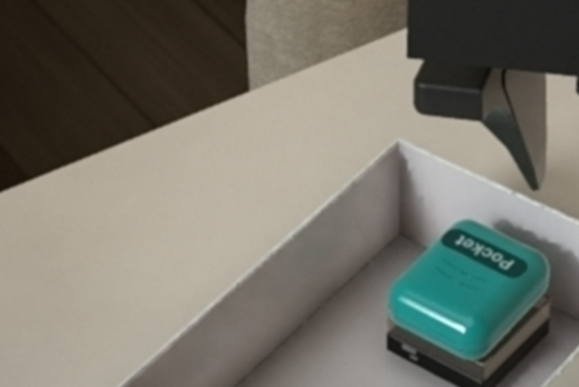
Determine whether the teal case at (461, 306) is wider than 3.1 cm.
yep
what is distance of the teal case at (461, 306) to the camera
Measured from the camera, the teal case at (461, 306) is 80.9 cm away.
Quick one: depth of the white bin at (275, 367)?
Measured from the camera, the white bin at (275, 367) is 84.2 cm away.
